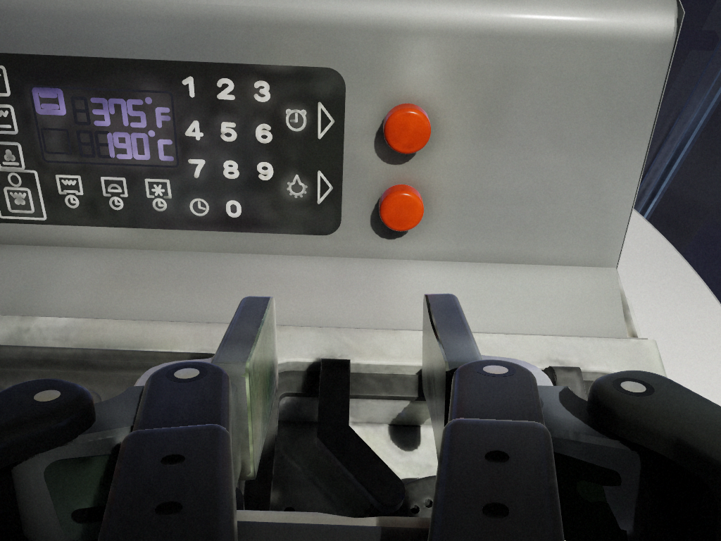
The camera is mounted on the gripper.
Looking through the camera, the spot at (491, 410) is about 3.6 inches away.
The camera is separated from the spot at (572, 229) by 9.3 inches.
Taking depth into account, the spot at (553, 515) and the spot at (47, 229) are 8.4 inches apart.
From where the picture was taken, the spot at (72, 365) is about 8.3 inches away.
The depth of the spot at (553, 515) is 2.6 inches.
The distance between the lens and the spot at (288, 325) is 8.9 inches.
